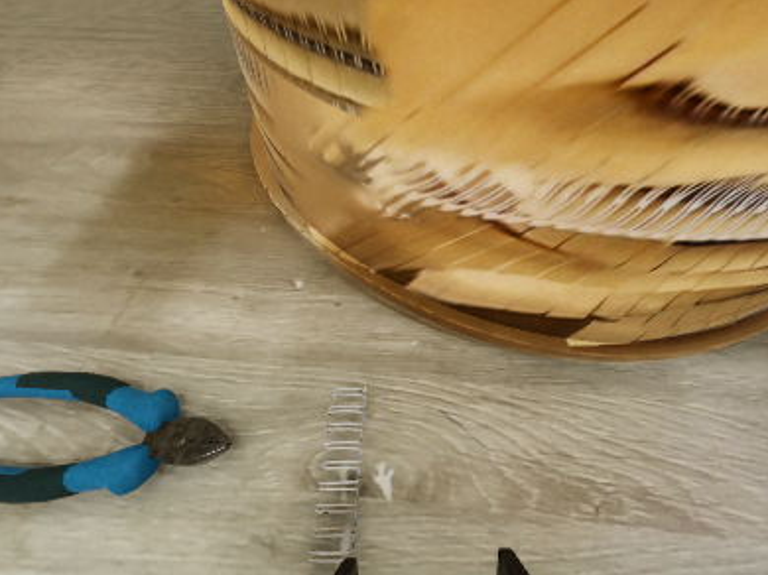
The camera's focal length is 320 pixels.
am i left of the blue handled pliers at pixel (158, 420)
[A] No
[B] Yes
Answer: [A] No
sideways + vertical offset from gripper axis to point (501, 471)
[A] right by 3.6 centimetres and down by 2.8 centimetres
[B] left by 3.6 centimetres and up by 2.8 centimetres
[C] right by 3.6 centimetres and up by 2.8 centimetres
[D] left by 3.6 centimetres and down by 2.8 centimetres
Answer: [A] right by 3.6 centimetres and down by 2.8 centimetres
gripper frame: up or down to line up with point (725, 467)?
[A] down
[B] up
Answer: [A] down
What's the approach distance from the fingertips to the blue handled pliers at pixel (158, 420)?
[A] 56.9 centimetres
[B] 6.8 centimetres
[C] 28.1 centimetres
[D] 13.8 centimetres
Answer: [B] 6.8 centimetres
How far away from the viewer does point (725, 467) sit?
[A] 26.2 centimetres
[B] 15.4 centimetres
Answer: [B] 15.4 centimetres
